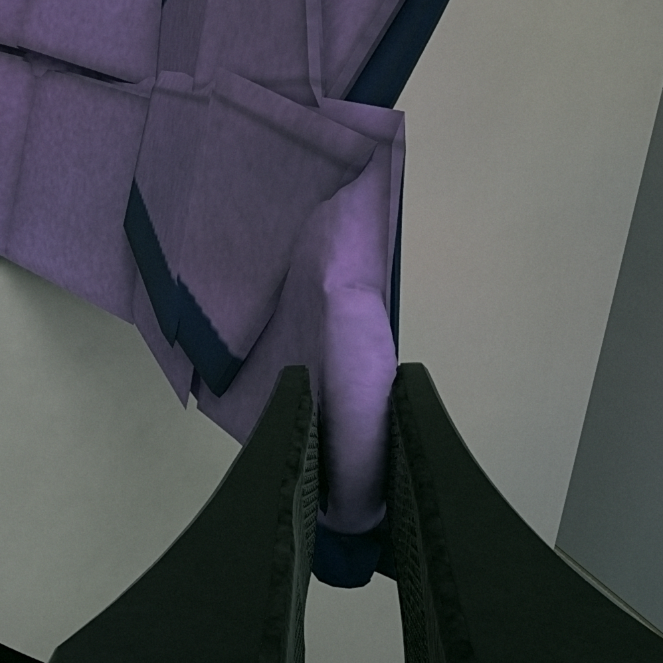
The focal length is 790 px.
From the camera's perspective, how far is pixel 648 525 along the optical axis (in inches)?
24.98

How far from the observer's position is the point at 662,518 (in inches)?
24.52

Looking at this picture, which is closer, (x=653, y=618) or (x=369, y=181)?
(x=369, y=181)

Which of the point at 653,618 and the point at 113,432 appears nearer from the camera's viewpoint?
the point at 113,432

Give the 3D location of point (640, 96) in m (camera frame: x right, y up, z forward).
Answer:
(0.180, 0.137, 0.457)

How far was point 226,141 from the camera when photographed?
0.586 ft

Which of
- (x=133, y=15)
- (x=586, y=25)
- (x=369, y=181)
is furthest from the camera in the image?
(x=586, y=25)

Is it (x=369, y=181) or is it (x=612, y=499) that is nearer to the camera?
(x=369, y=181)

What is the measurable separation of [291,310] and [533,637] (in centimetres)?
9.7

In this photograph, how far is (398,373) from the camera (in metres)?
0.127

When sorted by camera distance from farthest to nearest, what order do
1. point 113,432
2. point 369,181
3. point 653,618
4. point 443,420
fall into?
point 653,618 > point 113,432 > point 369,181 > point 443,420

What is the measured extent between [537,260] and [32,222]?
0.948 feet

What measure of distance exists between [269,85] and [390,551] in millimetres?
102

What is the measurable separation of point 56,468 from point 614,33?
0.370 m

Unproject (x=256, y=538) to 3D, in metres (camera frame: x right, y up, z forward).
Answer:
(-0.009, -0.024, 0.091)

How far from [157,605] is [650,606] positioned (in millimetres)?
647

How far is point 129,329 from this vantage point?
0.361m

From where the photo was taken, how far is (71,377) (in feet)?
1.170

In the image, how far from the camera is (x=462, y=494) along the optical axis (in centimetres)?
9.9

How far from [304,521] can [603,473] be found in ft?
2.020

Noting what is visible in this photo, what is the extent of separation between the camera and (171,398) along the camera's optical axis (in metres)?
0.385

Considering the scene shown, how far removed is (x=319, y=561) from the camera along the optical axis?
13.6cm

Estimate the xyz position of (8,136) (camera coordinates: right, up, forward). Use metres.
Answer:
(-0.123, 0.074, 0.299)
